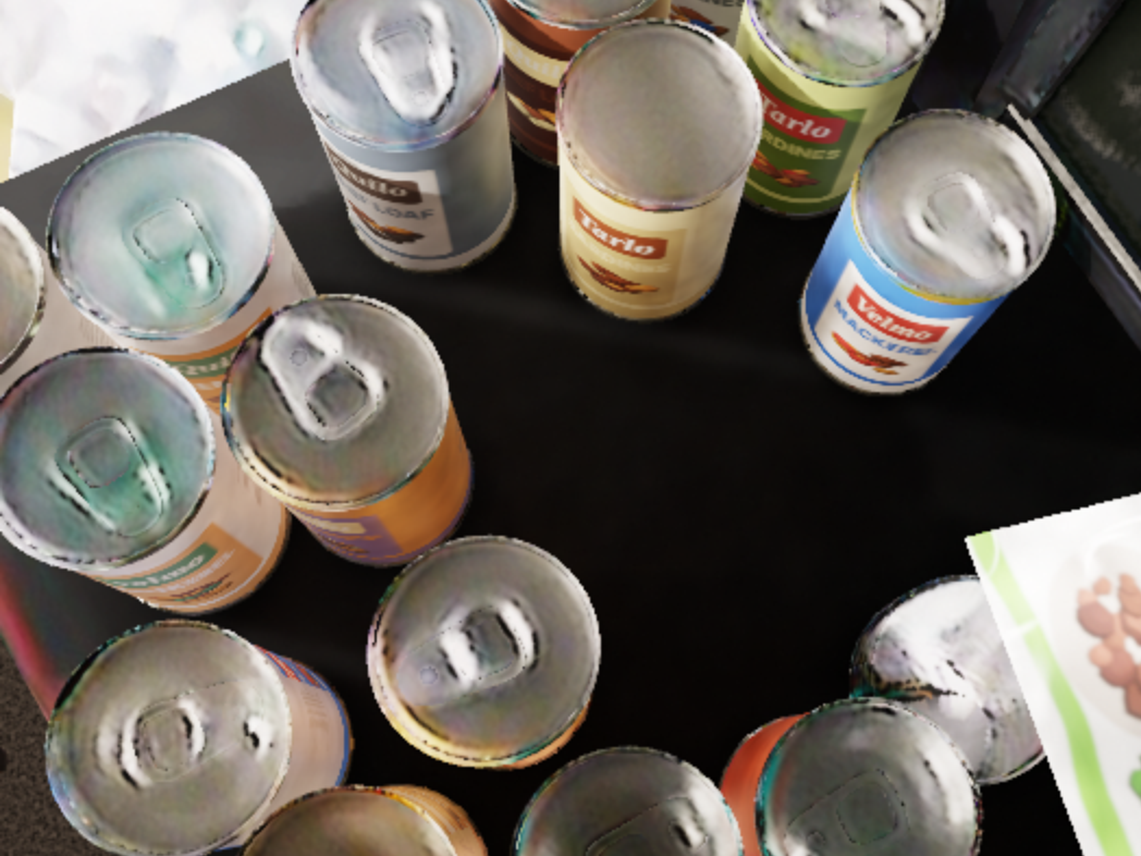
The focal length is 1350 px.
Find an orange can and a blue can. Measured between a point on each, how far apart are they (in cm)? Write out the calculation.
Orange can: pixel (305, 375), depth ~ 32.3 cm
Blue can: pixel (893, 262), depth ~ 34.4 cm
Difference in the image plane ~ 14.7 cm
Depth difference = 34.4 - 32.3 = 2.1 cm
Distance = sqrt(difference in the image plane**2 + depth difference**2) = sqrt(14.7**2 + 2.1**2) = 14.8 cm
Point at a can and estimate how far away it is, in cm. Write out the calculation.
Pixel: (493, 680)
Edges: (370, 628), (596, 673)
Apparent size = sqrt((596 - 370)**2 + (673 - 628)**2) = 230 px
Physical size ~ 5.3 cm
Distance = focal length * physical size / apparent size = 1350 * 5.3 / 230 = 31.1 cm
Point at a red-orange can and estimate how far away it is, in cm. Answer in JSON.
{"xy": [876, 809], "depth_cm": 31.4}
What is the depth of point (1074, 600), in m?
0.341
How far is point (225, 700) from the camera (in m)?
0.305
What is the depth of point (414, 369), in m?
0.327
